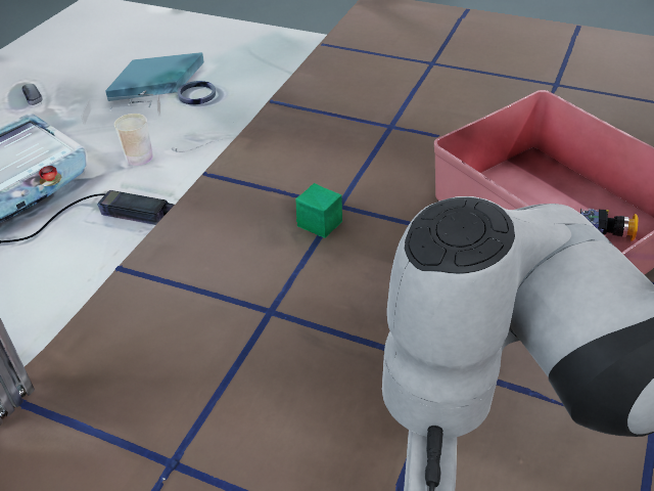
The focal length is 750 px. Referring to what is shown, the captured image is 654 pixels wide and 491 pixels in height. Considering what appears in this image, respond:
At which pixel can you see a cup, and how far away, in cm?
(132,124), 134.8 cm

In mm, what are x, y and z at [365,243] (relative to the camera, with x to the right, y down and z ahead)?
(55, -2, 1077)

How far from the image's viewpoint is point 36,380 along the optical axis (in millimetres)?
908

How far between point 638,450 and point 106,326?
0.656 metres

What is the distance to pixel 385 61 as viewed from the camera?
147.3 cm

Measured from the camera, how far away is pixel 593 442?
2.703 feet

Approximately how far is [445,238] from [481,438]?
425mm

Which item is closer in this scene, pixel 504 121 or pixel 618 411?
pixel 618 411

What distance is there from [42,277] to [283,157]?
0.428 meters

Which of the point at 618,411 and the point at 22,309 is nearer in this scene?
the point at 618,411

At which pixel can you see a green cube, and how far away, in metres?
(315, 213), 1.069 metres

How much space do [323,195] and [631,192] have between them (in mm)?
461

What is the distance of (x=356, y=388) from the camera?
88.7 cm

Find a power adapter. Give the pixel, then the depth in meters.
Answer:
(154, 214), 1.224 meters

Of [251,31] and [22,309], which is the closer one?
[22,309]

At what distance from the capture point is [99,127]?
4.838 feet

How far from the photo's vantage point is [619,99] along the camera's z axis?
1347 mm

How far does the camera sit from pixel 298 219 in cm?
109.7

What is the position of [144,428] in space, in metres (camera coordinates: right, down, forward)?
(-0.209, 0.209, 0.853)

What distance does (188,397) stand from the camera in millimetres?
883

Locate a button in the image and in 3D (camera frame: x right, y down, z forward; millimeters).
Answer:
(623, 227), at (413, -25, 1039)
